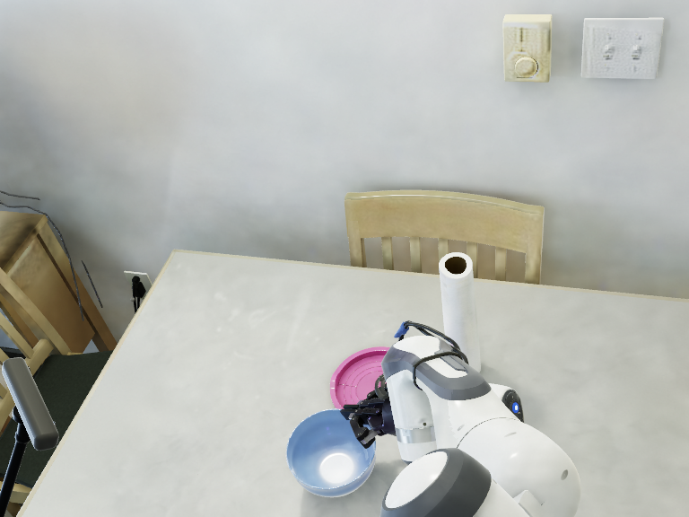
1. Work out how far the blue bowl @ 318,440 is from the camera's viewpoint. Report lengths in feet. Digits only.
4.5
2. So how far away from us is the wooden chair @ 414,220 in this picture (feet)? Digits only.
5.5
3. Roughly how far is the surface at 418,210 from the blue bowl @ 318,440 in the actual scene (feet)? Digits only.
1.8
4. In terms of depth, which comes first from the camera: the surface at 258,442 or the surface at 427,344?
surface at 427,344
